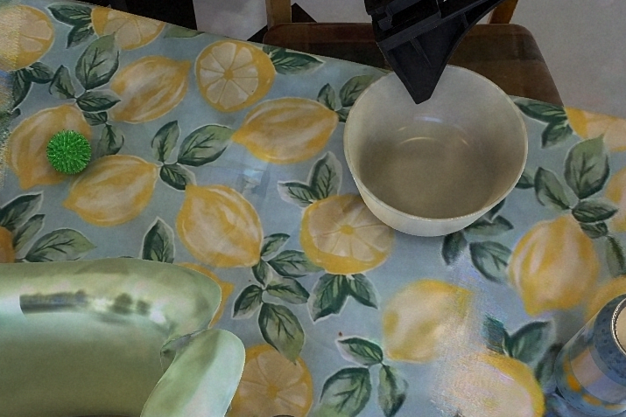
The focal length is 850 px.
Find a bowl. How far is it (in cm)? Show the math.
Location: (425, 191)
Edges: (362, 197), (503, 91)
Apparent size = sqrt((503 - 362)^2 + (197 - 91)^2) = 176 px
True size: about 14.9 cm
Depth = focal length * true size / apparent size = 850 * 14.9 / 176 = 72.0 cm
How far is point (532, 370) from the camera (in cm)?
68.0
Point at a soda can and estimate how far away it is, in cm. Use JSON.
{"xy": [605, 379], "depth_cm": 58.7}
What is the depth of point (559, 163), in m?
0.740
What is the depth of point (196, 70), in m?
0.795
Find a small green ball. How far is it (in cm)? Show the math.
Location: (64, 154)
Edges: (47, 147), (90, 156)
Apparent size = sqrt((90 - 47)^2 + (156 - 147)^2) = 44 px
True size: about 3.8 cm
Depth = focal length * true size / apparent size = 850 * 3.8 / 44 = 73.4 cm
